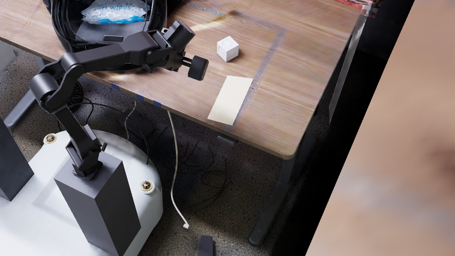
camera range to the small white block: 1.64 meters
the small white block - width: 0.08 meters
